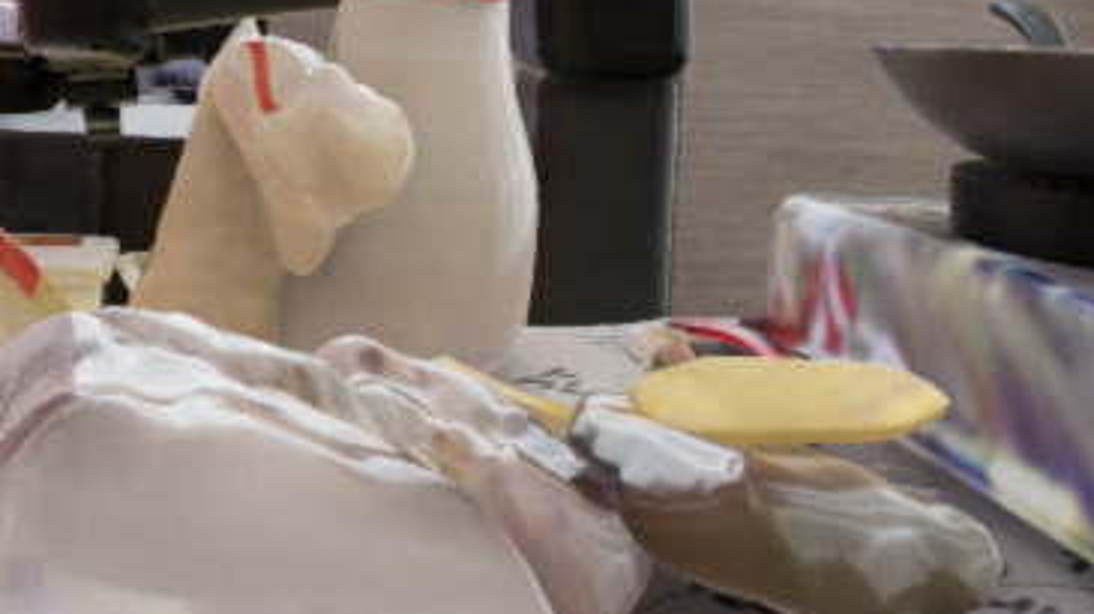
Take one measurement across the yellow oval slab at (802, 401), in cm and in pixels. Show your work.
Physical span ≈ 13.3 cm
Edge pixels: (629, 401), (950, 401)
Span in pixels = 950 - 629 = 321 px
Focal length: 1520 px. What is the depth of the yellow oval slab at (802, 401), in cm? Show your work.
Distance = focal length · physical span / span in pixels = 1520 · 13.3 / 321 = 63.0 cm
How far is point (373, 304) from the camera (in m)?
0.812
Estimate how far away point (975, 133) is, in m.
0.726
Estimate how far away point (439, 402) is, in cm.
61.1
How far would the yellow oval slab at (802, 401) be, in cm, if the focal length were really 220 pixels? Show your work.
Distance = focal length · physical span / span in pixels = 220 · 13.3 / 321 = 9.1 cm
